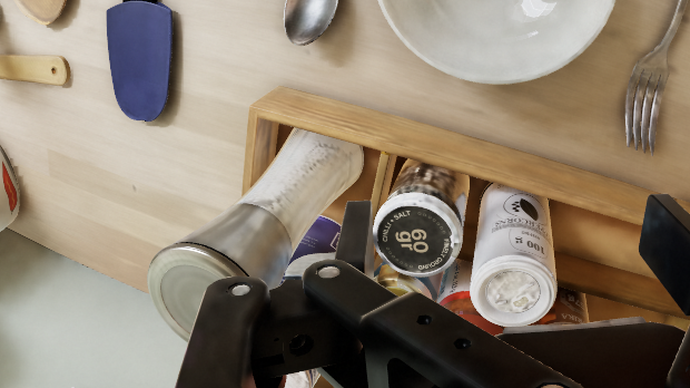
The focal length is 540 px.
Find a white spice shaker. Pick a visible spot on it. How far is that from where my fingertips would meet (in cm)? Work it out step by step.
Where the fingertips would meet: at (507, 207), depth ≈ 17.2 cm
White spice shaker: at (523, 261), depth ≈ 28.8 cm
Forward = object depth - fingertip depth = 28.8 - 17.2 = 11.6 cm
Right of the fingertips ≈ 2.8 cm
Down from the fingertips ≈ 3.3 cm
Straight-line distance = √(forward² + right² + down²) = √(11.6² + 2.8² + 3.3²) = 12.4 cm
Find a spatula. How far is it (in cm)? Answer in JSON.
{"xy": [138, 41], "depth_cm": 38.1}
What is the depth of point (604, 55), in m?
0.346
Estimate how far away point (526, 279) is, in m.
0.295
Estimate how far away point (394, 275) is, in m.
0.348
